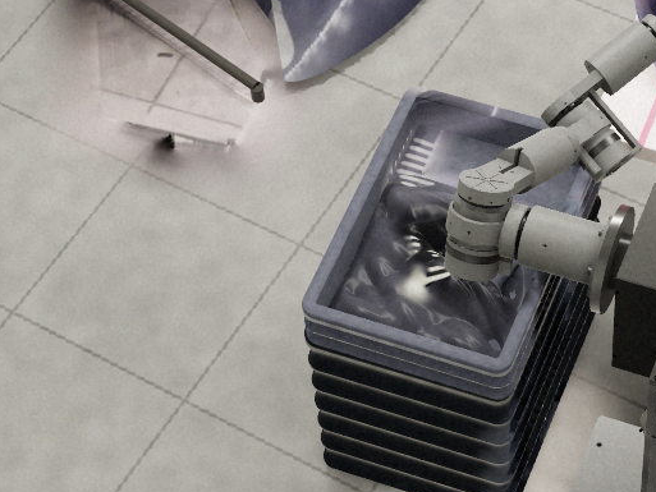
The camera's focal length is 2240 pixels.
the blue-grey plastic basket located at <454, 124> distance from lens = 4.36 meters
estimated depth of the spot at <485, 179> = 3.36 meters
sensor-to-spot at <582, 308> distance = 4.52 meters
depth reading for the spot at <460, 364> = 3.99 meters
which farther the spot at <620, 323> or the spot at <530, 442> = the spot at <530, 442>
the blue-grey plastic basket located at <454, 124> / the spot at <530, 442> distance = 0.65 meters
